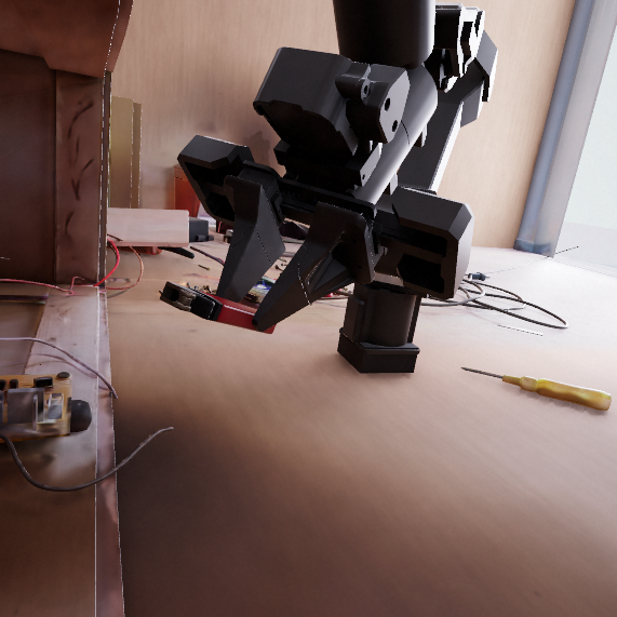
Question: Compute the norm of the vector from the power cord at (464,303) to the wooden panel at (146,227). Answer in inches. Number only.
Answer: 19.9

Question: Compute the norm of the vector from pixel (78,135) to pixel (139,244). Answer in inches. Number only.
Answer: 5.8

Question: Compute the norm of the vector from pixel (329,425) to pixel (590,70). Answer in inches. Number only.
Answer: 72.1

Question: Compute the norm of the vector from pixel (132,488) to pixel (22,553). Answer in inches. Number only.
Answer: 2.9

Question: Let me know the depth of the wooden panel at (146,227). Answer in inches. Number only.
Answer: 27.6

